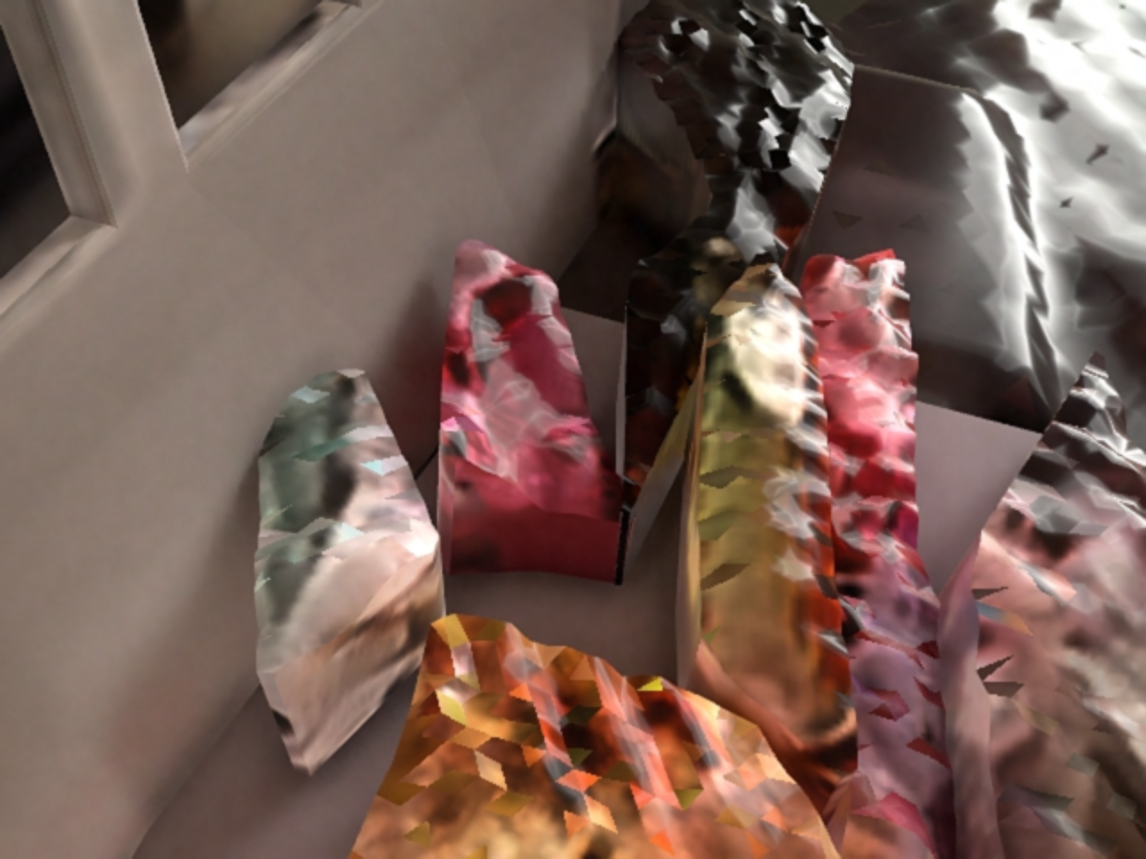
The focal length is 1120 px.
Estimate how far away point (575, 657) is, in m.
0.201
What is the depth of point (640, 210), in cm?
35.9
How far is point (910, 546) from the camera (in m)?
0.252
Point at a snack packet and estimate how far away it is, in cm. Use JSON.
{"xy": [326, 641], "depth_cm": 20.7}
